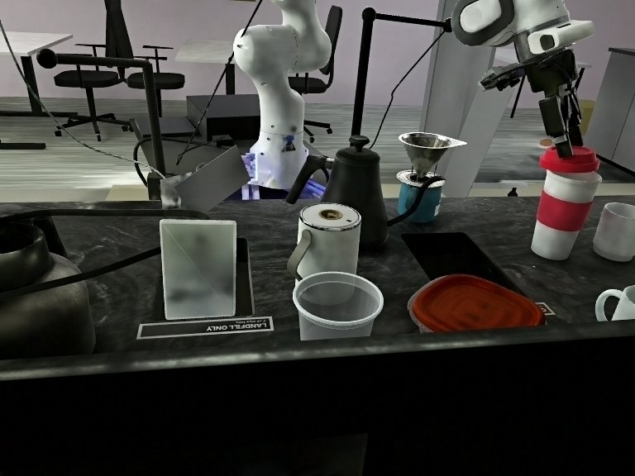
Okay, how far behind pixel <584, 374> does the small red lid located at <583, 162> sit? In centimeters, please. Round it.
25 centimeters.

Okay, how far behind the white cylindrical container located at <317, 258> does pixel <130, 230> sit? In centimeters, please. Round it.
22 centimeters.

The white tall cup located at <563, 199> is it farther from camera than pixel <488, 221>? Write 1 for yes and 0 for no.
0

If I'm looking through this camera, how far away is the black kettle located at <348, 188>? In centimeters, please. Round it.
87 centimeters.

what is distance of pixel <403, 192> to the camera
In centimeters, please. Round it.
101 centimeters.

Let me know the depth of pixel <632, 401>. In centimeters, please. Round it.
61 centimeters.

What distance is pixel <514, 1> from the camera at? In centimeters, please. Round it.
80 centimeters.

